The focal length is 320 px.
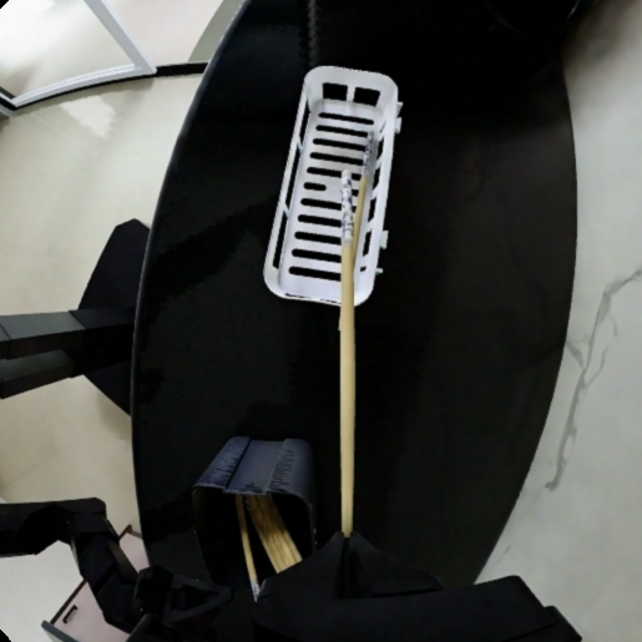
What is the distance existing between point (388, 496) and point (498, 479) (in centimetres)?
15.9

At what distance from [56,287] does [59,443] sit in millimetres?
840

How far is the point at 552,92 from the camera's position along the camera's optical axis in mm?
316

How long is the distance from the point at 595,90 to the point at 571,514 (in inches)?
23.10

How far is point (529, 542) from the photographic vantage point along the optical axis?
0.293 m

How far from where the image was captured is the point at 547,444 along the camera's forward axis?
0.330m

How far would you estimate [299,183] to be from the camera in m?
0.329

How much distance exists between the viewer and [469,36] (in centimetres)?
31.3

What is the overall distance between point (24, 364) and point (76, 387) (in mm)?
993

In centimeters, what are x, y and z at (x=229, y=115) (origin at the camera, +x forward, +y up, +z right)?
(32.9, 25.6, -11.8)

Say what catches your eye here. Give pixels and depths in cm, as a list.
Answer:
- wooden chopstick (345, 419): 14.5 cm
- white slotted tray (282, 284): 33.5 cm

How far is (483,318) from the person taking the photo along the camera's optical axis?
1.116 feet

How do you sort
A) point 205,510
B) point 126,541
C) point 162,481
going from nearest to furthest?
1. point 205,510
2. point 162,481
3. point 126,541

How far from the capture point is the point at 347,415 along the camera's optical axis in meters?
0.146

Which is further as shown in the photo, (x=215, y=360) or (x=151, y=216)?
(x=151, y=216)

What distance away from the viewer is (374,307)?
1.119 ft

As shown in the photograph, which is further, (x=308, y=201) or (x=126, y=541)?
(x=126, y=541)

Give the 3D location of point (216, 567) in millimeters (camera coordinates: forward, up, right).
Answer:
(254, -262, -116)
